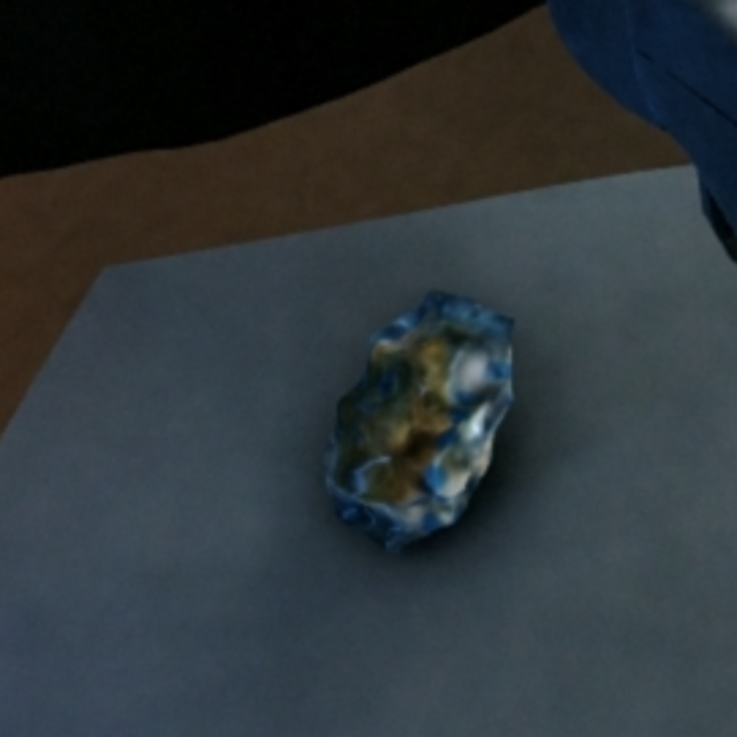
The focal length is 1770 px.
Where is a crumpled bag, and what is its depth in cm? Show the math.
Pixel: (444, 403)
Opposite edges: (363, 532), (477, 304)
Size in pixels = √((477 − 363)² + (532 − 304)²) = 255 px
Actual size ≈ 7.4 cm
Depth = focal length × actual size / size in pixels = 1770 × 7.4 / 255 = 51.4 cm
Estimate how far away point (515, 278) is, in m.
0.54
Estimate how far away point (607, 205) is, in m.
0.55
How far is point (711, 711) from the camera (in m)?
0.46
